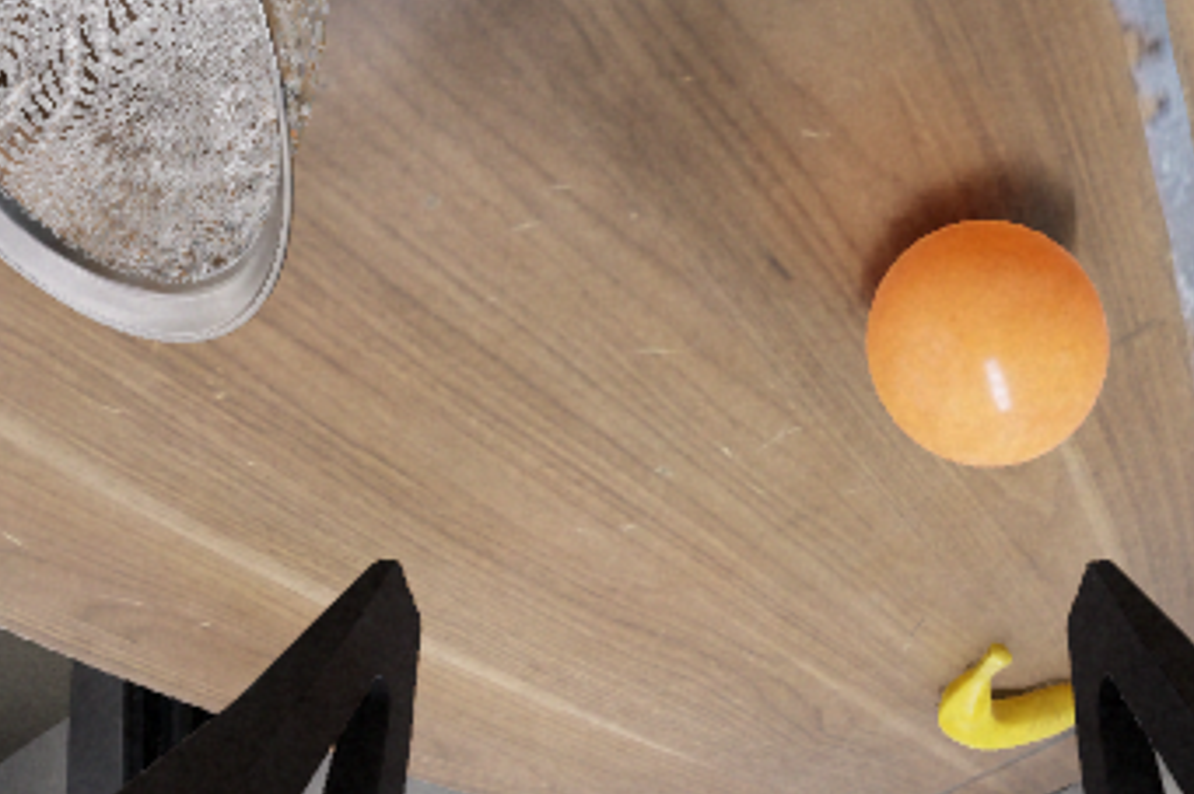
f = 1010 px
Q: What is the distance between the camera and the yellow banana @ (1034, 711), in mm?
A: The depth is 670 millimetres.
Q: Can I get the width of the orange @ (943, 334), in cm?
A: Just about 7 centimetres.
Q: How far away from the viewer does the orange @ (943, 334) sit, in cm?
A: About 27 centimetres from the camera.
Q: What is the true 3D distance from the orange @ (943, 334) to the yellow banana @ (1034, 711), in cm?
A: I get 48 centimetres.
